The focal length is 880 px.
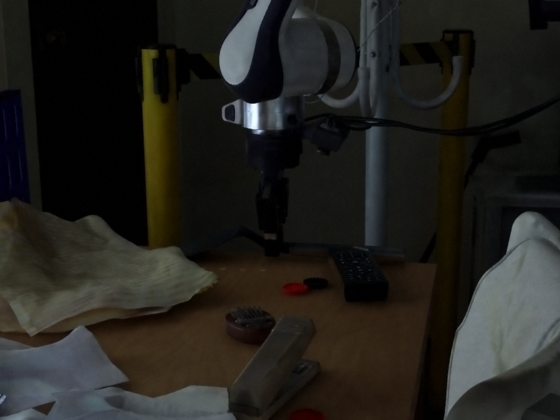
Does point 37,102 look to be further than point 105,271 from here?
Yes

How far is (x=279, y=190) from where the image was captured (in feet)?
3.986

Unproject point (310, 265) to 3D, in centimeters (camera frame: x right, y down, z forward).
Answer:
(4.2, 7.7, 122.1)

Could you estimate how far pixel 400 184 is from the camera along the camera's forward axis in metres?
2.810

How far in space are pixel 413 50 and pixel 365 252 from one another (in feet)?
2.953

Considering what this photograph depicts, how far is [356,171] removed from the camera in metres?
2.832

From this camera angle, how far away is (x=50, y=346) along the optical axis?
85.9 centimetres

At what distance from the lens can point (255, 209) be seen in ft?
9.647

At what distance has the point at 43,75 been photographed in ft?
6.833

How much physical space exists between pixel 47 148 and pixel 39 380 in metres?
1.381

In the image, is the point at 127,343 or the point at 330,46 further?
the point at 330,46

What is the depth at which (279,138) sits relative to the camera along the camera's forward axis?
1181mm

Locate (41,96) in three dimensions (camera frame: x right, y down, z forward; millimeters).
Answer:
(-560, -265, 2056)

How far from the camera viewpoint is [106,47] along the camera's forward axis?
2399 millimetres

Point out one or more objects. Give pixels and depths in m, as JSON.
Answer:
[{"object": "barrier post", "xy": [165, 76], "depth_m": 1.573}, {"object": "beige cloth", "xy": [85, 258], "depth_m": 1.135}, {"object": "white coat stand", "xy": [369, 73], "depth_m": 1.314}, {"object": "black remote control", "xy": [350, 265], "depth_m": 1.129}]

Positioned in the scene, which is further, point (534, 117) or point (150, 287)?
point (534, 117)

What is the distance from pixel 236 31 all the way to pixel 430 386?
1.469 meters

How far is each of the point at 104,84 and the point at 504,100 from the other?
119.5 cm
